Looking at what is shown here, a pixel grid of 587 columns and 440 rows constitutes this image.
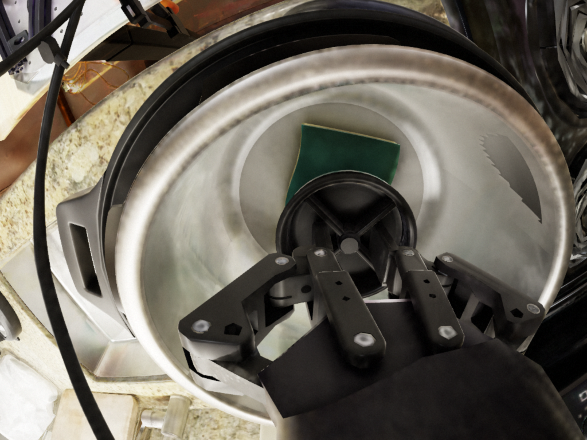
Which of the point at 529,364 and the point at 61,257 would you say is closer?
the point at 529,364

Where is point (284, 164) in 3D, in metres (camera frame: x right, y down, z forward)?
(-0.006, -0.041, 0.206)

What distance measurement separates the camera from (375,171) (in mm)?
197

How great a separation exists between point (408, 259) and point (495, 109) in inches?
2.94

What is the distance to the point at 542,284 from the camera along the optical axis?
9.9cm

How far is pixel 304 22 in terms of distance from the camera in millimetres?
70

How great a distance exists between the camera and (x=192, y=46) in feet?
0.750

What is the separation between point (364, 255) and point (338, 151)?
0.073 metres

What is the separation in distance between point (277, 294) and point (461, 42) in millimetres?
119

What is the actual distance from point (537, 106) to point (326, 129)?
0.227 metres

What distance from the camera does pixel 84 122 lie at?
257 millimetres

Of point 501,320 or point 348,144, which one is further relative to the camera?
point 348,144

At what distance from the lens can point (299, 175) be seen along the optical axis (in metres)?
0.198

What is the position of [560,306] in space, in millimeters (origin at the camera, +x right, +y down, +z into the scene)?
(444, 144, 315)

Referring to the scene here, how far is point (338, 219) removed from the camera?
17.0 cm

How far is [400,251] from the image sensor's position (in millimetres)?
125

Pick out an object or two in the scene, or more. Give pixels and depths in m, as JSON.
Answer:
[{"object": "silver faucet", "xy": [172, 419], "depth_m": 0.469}]

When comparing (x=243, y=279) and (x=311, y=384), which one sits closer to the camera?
(x=311, y=384)
